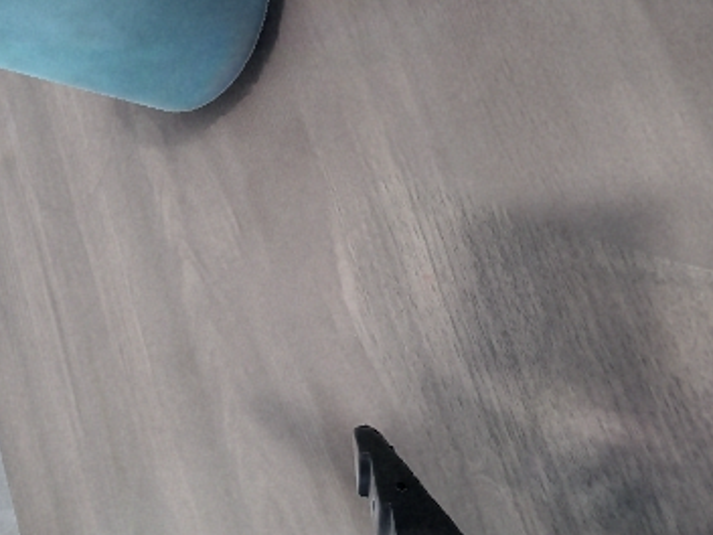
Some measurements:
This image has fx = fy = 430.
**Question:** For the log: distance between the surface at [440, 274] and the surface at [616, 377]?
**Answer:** 0.054m

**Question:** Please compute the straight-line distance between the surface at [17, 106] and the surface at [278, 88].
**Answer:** 0.238m

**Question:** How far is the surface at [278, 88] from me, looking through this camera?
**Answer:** 0.167m

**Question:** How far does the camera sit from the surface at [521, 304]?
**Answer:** 0.129m

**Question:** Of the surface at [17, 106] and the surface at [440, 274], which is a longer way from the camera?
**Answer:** The surface at [17, 106]

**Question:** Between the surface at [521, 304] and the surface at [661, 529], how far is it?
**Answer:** 0.066m

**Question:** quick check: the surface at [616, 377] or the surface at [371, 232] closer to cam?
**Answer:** The surface at [616, 377]

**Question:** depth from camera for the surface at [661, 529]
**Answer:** 0.117m

